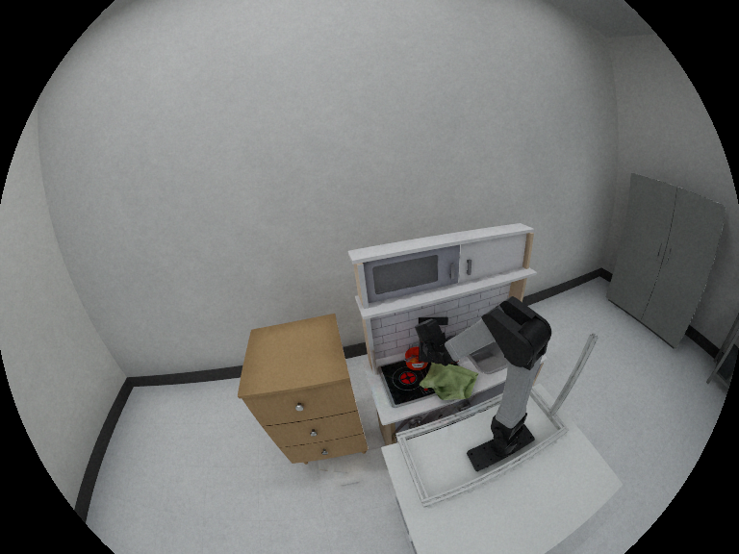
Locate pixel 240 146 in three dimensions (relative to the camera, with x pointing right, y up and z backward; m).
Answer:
(-0.603, 0.607, -1.000)

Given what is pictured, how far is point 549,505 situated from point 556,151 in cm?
199.2

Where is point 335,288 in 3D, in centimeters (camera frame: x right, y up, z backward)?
(-19.0, -6.1, -143.1)

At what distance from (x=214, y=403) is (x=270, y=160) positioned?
4.884ft

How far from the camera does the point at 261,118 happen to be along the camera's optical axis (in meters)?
0.968

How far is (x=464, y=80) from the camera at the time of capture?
1065 millimetres

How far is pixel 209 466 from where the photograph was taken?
0.925 metres

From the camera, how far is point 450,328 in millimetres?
958

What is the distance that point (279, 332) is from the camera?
90.4cm

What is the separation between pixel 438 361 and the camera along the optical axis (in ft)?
2.085

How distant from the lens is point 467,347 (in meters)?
0.544

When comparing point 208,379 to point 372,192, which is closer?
point 372,192

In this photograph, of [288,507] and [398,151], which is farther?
[398,151]

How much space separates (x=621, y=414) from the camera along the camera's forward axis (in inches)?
32.55

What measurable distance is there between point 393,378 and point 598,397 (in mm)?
1337

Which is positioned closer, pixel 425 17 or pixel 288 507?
pixel 288 507

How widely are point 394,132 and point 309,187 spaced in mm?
501
